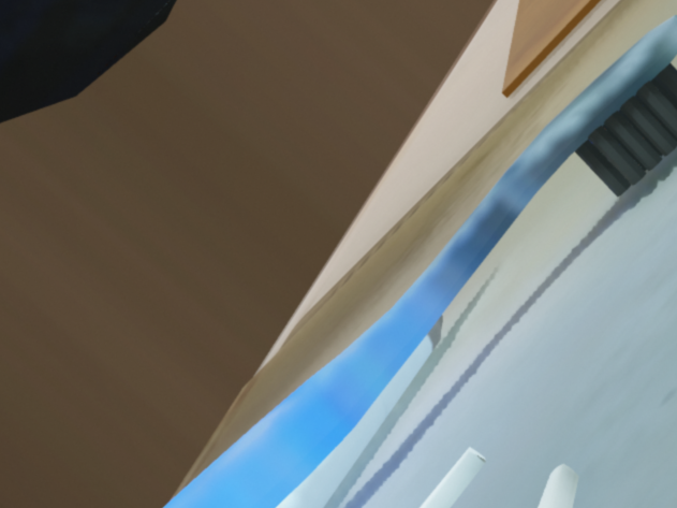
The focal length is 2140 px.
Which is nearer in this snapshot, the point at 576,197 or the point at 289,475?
the point at 289,475

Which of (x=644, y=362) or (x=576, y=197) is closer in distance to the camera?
(x=644, y=362)

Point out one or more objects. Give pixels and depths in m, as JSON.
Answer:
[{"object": "blue handled brush", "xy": [619, 124], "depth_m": 0.289}]

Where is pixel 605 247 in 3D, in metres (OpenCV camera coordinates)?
(0.036, -0.001, 0.290)

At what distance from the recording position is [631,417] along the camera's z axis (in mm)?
216

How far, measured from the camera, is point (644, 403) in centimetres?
21.6

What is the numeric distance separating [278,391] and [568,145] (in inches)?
7.31

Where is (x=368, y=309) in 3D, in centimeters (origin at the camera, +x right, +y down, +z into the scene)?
(0.6, 1.2, 44.2)

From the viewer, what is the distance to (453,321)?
0.35m

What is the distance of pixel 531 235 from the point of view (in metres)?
0.35

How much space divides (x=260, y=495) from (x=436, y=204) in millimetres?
196

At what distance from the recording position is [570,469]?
0.18 metres

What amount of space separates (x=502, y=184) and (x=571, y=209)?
40mm

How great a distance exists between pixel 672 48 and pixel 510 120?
0.646ft

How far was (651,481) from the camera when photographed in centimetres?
19.4

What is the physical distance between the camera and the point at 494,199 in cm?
29.6

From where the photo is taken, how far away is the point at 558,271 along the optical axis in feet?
1.00
